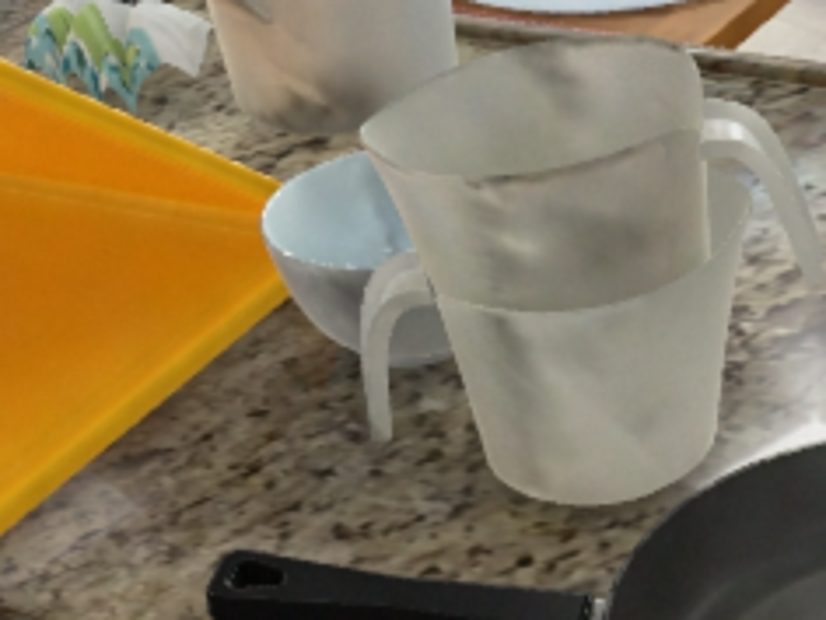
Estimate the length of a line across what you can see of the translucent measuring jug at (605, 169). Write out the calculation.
True size ≈ 16.3 cm
Opposite edges: (388, 195), (783, 149)
Apparent size = √((783 - 388)² + (195 - 149)²) = 398 px
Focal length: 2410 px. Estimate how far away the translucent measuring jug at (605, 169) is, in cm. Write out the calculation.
Distance from the camera = focal length · true size / apparent size = 2410 · 16.3 / 398 = 98.7 cm
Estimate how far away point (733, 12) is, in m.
1.435
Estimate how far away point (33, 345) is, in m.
1.146
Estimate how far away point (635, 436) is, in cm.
97.8
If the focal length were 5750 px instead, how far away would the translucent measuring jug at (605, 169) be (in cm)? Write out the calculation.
Distance from the camera = focal length · true size / apparent size = 5750 · 16.3 / 398 = 235.5 cm
